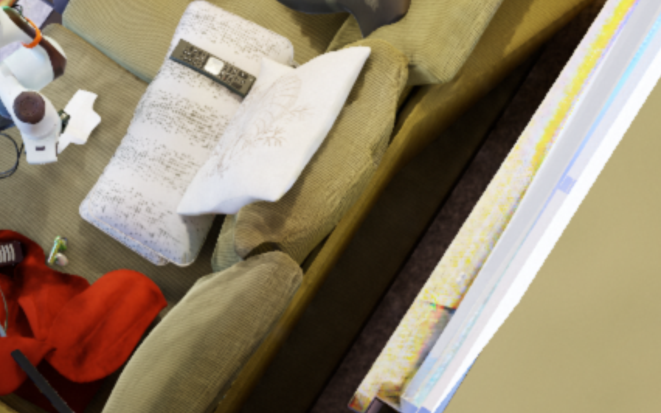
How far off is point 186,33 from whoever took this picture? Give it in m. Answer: 4.5 metres
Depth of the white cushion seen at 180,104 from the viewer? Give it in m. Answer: 4.5 metres
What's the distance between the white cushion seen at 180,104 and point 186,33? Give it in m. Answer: 0.2 metres
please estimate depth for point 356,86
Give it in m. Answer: 4.3 metres
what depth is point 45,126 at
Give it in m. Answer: 4.2 metres
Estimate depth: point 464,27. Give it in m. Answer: 4.3 metres
